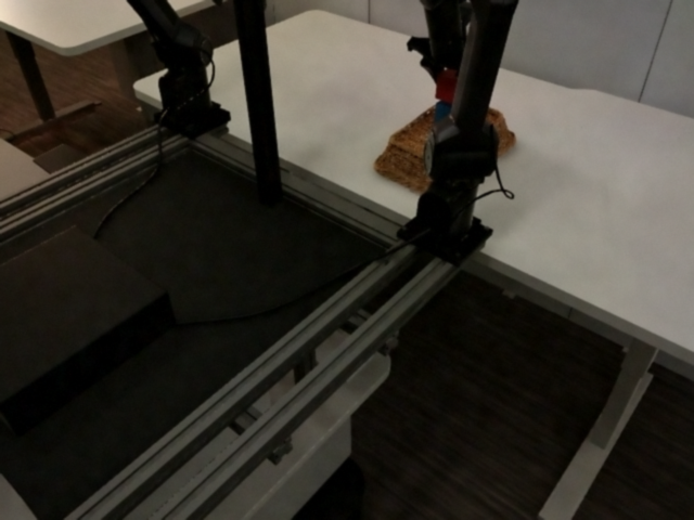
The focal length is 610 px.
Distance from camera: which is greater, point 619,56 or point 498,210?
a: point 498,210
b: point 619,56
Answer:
b
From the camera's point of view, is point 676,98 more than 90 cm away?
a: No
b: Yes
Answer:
b
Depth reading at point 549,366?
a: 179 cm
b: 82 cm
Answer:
a
